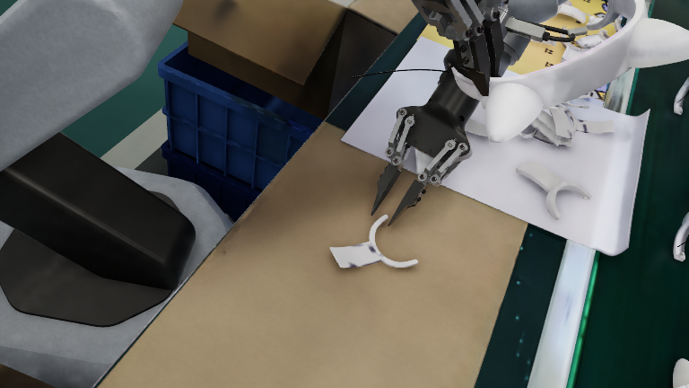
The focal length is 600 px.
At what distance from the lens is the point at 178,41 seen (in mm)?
2077

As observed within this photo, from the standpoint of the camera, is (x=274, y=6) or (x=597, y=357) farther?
(x=274, y=6)

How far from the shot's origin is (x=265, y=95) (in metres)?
1.58

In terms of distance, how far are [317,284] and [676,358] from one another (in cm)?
38.9

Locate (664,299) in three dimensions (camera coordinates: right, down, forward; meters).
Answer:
(0.367, 0.121, 0.685)

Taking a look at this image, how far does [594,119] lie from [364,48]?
0.50m

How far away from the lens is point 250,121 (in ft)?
4.03

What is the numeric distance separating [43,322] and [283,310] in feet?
1.97

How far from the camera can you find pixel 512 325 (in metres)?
0.62

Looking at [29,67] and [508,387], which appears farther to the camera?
[29,67]

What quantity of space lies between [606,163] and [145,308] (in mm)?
766

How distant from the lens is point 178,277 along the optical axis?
104.6 cm

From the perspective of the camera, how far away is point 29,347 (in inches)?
37.63

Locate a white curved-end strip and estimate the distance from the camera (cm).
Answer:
(362, 252), 64.1 cm

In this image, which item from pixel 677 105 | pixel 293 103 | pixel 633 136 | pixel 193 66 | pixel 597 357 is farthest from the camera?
pixel 193 66

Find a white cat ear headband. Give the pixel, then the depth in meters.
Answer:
(603, 60), 0.431 meters

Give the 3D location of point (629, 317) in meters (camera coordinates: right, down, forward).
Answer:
(0.314, 0.136, 0.659)

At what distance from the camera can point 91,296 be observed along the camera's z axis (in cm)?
102.3

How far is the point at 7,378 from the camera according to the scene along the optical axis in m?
0.82
